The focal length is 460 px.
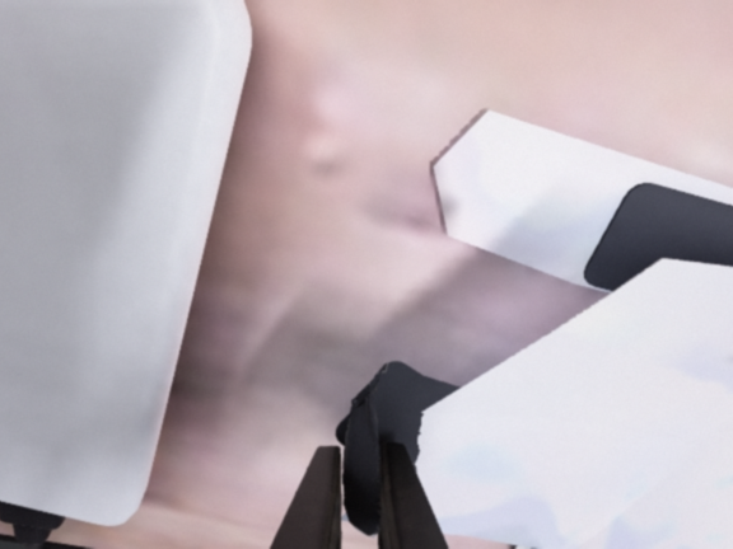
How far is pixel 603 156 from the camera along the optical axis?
0.098 m

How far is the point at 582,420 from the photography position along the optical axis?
11.5 centimetres

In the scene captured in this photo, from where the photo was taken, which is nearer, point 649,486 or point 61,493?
point 61,493

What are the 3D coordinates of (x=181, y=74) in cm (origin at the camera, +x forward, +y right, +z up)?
(7.2, -3.0, 3.2)

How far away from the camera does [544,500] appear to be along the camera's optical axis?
132mm

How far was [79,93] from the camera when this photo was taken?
7.3cm

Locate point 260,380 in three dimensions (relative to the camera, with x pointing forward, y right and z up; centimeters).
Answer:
(12.8, -3.0, -3.0)

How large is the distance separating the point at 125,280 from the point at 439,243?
0.225 ft

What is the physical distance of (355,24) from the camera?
8.5cm

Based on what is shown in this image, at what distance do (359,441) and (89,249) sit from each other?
0.063m

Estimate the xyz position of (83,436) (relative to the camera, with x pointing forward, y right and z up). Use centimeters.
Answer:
(11.3, -7.2, -4.1)

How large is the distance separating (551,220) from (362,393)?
0.186 feet

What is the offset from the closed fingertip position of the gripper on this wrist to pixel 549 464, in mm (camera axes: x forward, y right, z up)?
(23, 48, -9)

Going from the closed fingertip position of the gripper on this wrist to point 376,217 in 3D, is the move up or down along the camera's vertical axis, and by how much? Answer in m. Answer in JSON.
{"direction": "up", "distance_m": 0.053}

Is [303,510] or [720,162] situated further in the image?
[720,162]

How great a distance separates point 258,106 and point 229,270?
3.9cm

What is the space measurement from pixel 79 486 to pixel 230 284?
7.3cm

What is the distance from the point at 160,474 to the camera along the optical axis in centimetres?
14.7

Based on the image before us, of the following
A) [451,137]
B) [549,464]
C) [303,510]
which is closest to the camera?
[303,510]

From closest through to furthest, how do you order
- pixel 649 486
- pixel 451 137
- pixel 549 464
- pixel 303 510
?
pixel 303 510, pixel 451 137, pixel 549 464, pixel 649 486

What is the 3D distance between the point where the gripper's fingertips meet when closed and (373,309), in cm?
3.6

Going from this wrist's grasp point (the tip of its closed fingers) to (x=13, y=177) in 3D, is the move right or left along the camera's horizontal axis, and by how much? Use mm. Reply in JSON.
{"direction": "left", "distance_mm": 61}

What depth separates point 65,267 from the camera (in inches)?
3.50

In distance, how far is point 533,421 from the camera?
0.361ft

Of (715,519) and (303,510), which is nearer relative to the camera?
(303,510)

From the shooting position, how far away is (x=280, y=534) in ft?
0.226

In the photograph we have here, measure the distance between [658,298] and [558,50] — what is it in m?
0.050
